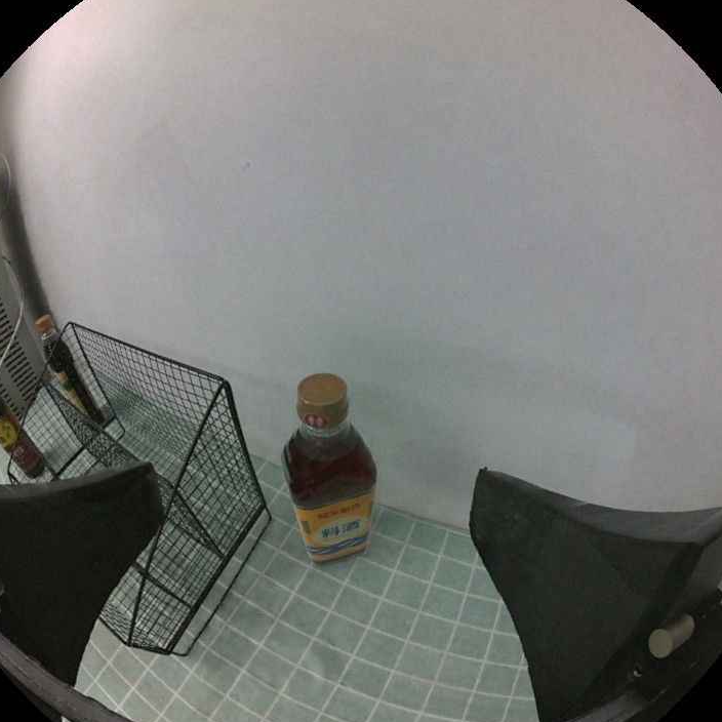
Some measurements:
Let me know the depth of the cooking wine bottle located at (326,491).
Options: 31.8 cm | 22.0 cm | 46.0 cm | 15.2 cm
22.0 cm
What is the distance between the camera and the dark soy sauce bottle located at (7,425)?
Options: 52.2 cm | 28.8 cm
28.8 cm
Between the spot at pixel (348,206) and the black wire container located at (170,487), what's the distance?
Options: 24.7 cm | 13.4 cm | 45.5 cm
24.7 cm
Hey, which is nearer the camera, the spot at pixel (638,430) or the spot at pixel (677,329)?
Options: the spot at pixel (677,329) | the spot at pixel (638,430)
the spot at pixel (677,329)
Next: depth of the black wire container located at (170,487) minus depth of the spot at pixel (459,101).
Options: 56.8 cm | 12.4 cm | 5.8 cm | 26.5 cm
5.8 cm
